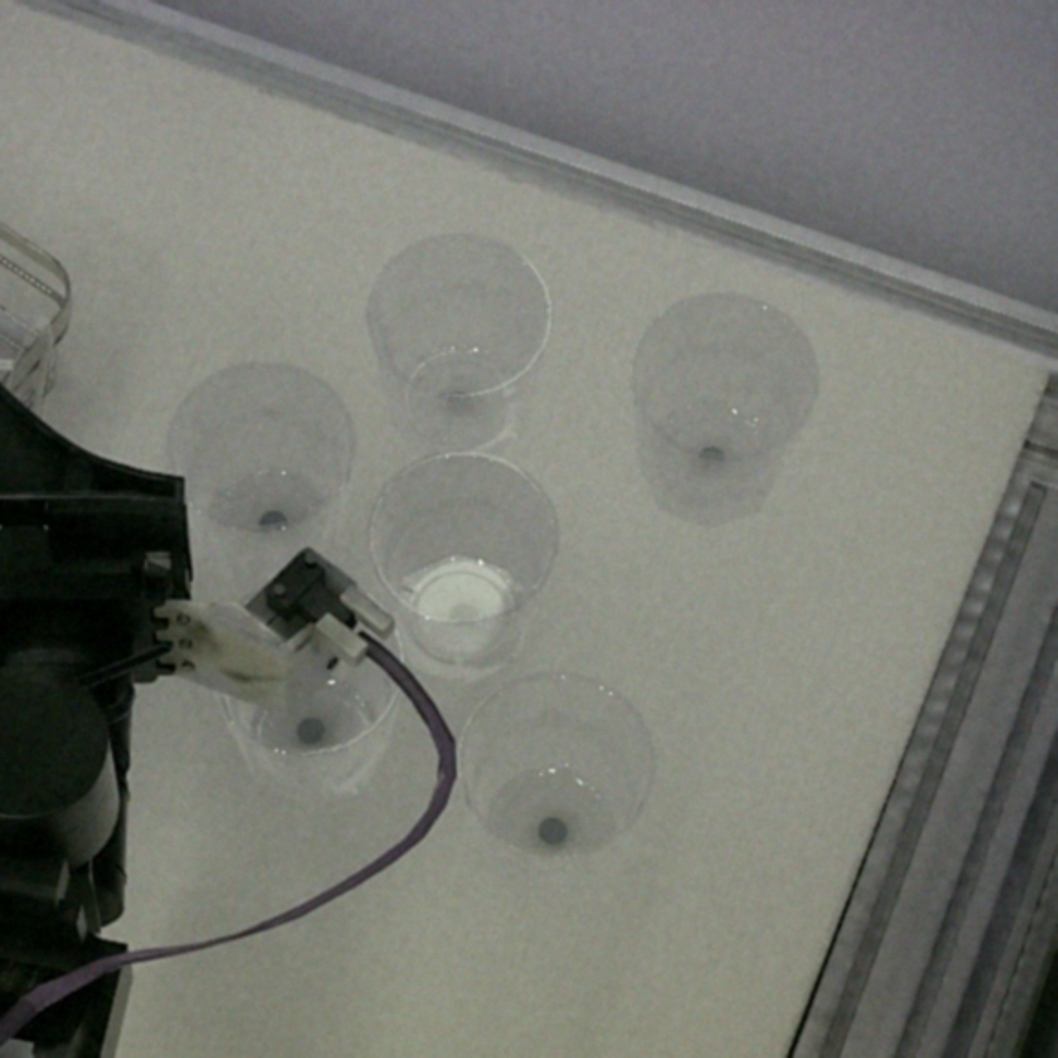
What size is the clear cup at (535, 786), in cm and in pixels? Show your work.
Physical span ≈ 8.1 cm
Opposite edges: (459, 786), (653, 786)
Span in the image = 653 - 459 = 194 px
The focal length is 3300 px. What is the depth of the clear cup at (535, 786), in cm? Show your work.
Depth = focal length * physical span / span in the image = 3300 * 8.1 / 194 = 137.8 cm
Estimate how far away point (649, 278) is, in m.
1.58
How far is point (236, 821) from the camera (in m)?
1.47
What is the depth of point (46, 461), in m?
1.20
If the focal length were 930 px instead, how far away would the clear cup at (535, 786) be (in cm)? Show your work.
Depth = focal length * physical span / span in the image = 930 * 8.1 / 194 = 38.8 cm
